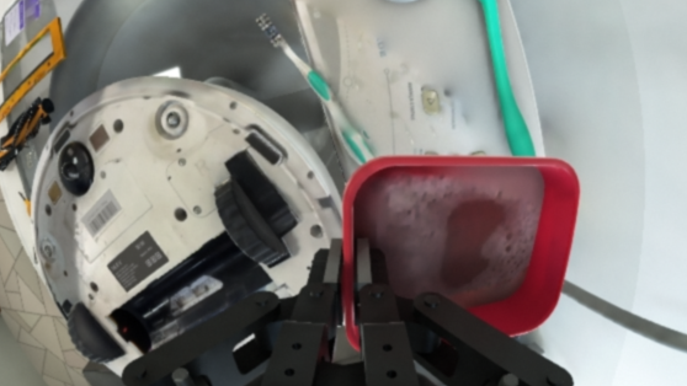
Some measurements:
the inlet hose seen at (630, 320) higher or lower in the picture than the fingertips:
Lower.
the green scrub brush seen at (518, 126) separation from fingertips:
21 cm.
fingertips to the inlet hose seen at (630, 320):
Right 27 cm / down 12 cm / forward 4 cm.
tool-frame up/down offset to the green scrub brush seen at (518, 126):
Up 4 cm.
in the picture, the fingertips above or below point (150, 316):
Above.
